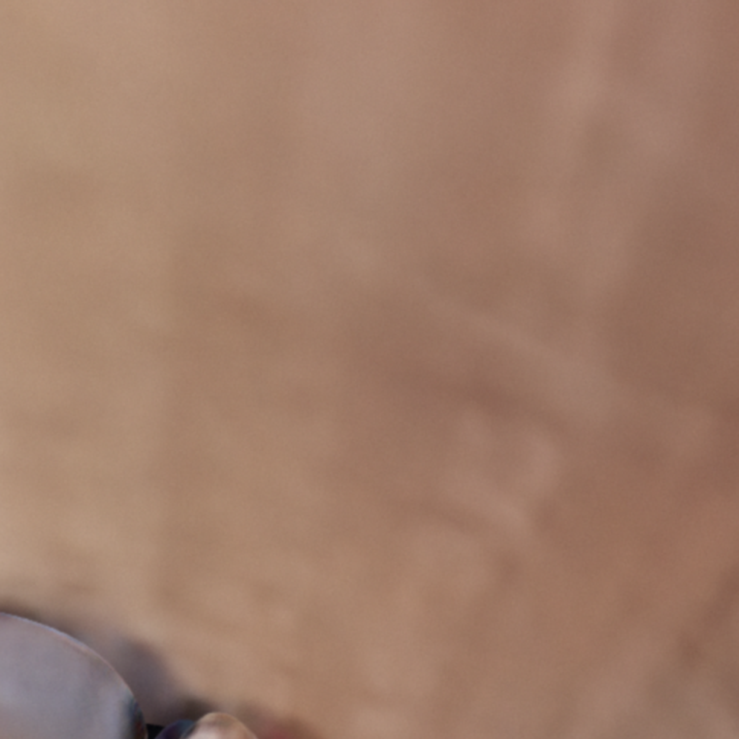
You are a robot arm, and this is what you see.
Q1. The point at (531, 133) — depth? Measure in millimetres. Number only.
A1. 186

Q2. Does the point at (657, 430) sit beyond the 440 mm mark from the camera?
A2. nope

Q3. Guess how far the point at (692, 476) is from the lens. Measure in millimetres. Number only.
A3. 204

